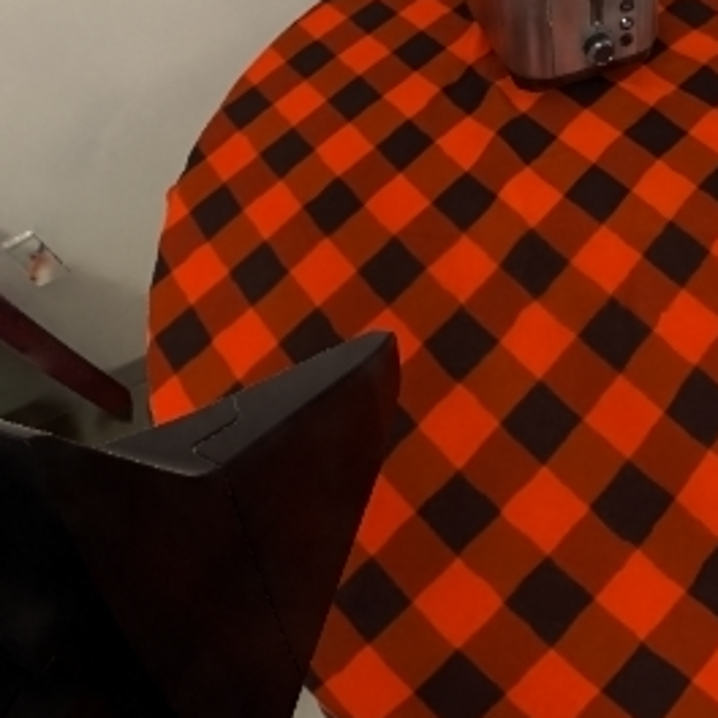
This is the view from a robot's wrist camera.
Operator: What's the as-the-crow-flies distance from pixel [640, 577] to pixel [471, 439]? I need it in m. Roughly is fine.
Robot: It's about 0.14 meters.
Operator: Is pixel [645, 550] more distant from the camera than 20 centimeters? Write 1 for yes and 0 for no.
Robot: 1
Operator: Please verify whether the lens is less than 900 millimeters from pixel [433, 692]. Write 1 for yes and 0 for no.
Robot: 1
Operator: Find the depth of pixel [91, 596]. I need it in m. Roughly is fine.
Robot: Somewhere near 0.05 meters.
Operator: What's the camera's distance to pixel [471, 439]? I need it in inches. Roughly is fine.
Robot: Maybe 17 inches.
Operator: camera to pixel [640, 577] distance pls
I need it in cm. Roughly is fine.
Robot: Estimated at 37 centimeters.
